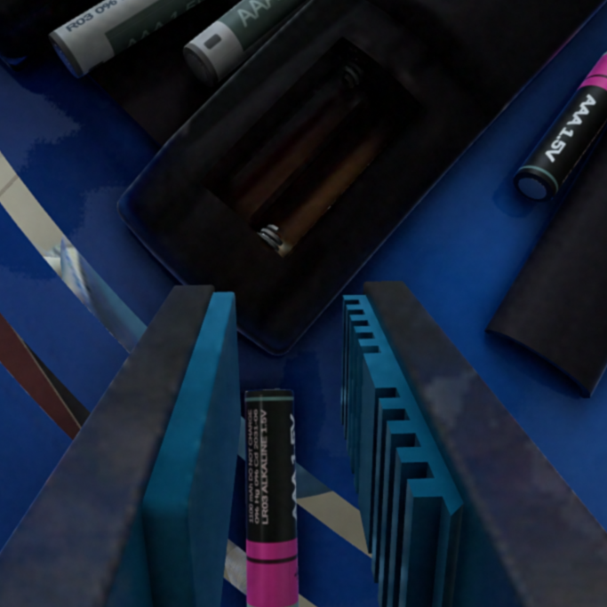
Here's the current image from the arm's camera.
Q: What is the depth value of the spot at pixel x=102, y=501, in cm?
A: 3.6 cm.
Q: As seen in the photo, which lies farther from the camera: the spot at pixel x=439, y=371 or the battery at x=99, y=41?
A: The battery at x=99, y=41.
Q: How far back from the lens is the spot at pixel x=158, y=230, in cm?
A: 11.6 cm.
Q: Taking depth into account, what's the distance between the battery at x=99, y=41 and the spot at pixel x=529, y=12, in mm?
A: 96 mm.
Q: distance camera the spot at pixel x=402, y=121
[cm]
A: 13.3 cm.
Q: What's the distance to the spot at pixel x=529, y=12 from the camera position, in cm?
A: 12.9 cm.
